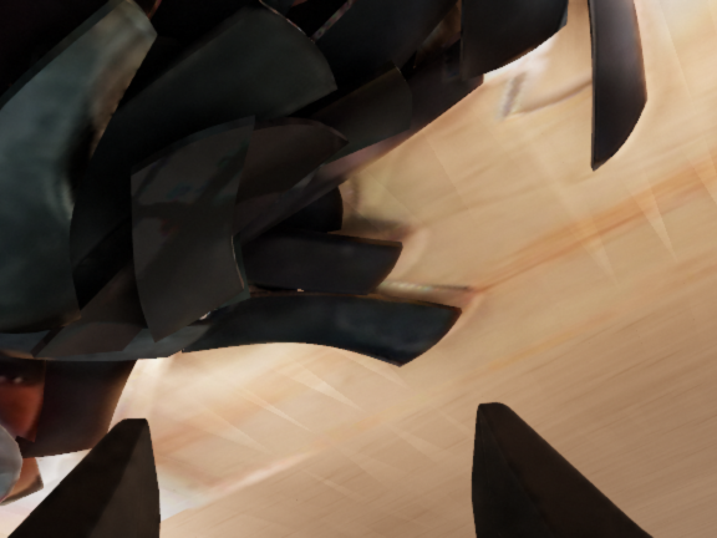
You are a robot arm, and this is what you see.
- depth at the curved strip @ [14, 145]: 12.0 cm.
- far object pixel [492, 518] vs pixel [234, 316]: Pixel [234, 316].
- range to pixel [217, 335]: 21.4 cm.
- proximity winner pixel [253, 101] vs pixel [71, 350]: Pixel [253, 101].
